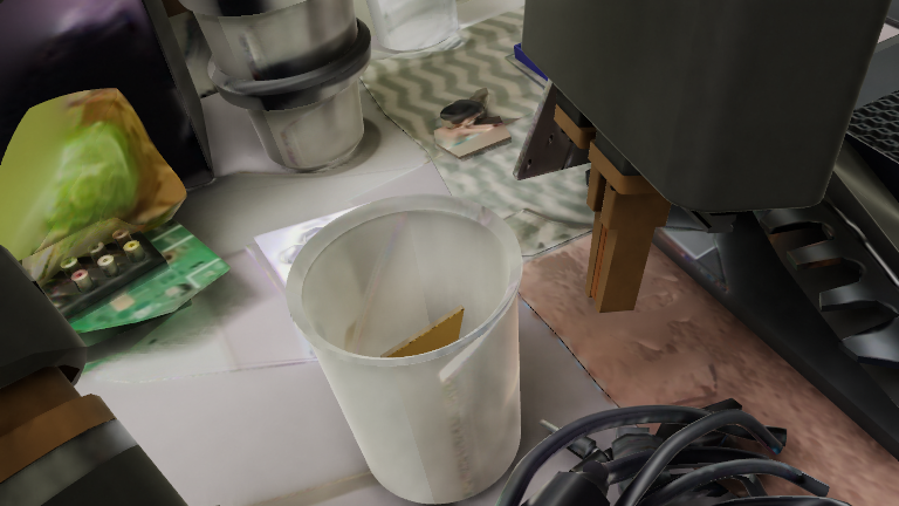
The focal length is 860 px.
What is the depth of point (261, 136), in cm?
50.7
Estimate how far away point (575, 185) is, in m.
0.470
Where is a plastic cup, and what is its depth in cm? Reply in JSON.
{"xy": [426, 415], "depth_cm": 28.9}
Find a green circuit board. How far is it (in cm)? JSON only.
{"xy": [118, 277], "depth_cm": 41.6}
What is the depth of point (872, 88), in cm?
47.2
